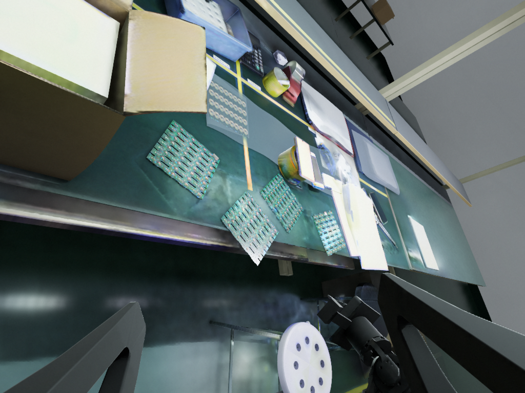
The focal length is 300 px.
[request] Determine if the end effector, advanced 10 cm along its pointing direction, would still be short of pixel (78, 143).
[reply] yes
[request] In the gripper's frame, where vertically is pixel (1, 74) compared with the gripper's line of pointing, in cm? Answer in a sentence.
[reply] In the gripper's frame, pixel (1, 74) sits relative to its pointing line, up or down, at 6.6 cm up.
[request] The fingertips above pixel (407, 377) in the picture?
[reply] Yes.
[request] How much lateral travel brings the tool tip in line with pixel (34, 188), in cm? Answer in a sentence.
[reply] Taken left-right from the claw, pixel (34, 188) is located 30.0 cm left.
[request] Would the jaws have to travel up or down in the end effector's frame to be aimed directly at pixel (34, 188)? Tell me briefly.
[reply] It's down in the gripper's frame.
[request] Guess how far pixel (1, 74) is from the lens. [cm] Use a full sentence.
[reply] The distance from the camera to pixel (1, 74) comes out to 26.9 cm.
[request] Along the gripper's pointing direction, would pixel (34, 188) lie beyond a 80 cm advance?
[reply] no
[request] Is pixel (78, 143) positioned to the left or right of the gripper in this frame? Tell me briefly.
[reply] Pixel (78, 143) lies to the gripper's left.
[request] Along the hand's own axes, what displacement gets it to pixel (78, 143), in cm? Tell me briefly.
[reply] Shift 20.8 cm left, 1.6 cm down and 28.9 cm forward.
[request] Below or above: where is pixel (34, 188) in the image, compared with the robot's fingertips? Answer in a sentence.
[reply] In the image, pixel (34, 188) is above the robot's fingertips.
